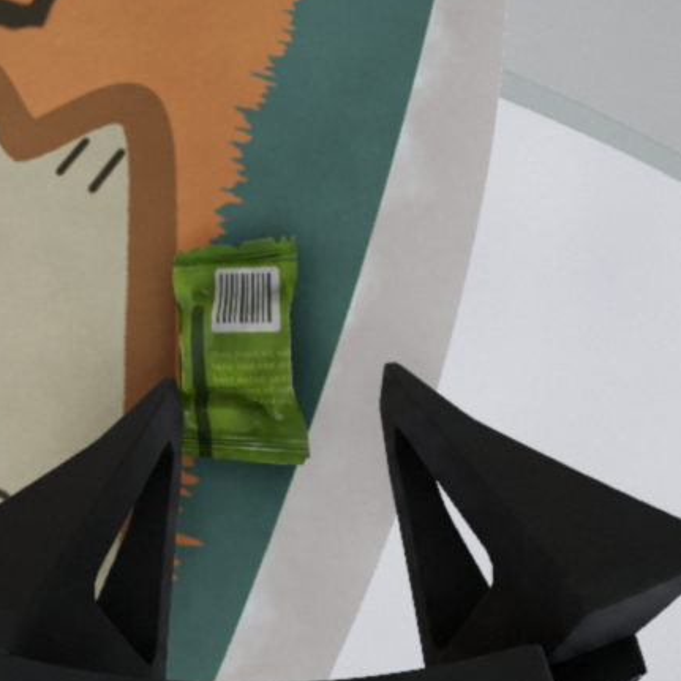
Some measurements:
[INFO] lens-to-spot at pixel x=402, y=506 distance: 4 in
[INFO] nearer the camera, the green candy packet at pixel x=247, y=384 or the spot at pixel x=112, y=526: The spot at pixel x=112, y=526
[INFO] less depth (the spot at pixel x=138, y=452 vs the spot at pixel x=267, y=327): The spot at pixel x=138, y=452
[INFO] depth of the spot at pixel x=220, y=342: 5 in
[INFO] Distance (the spot at pixel x=402, y=506, the spot at pixel x=138, y=452): 2 in
[INFO] depth of the spot at pixel x=446, y=555: 4 in
[INFO] d(the green candy packet at pixel x=247, y=384, the spot at pixel x=446, y=555): 2 in
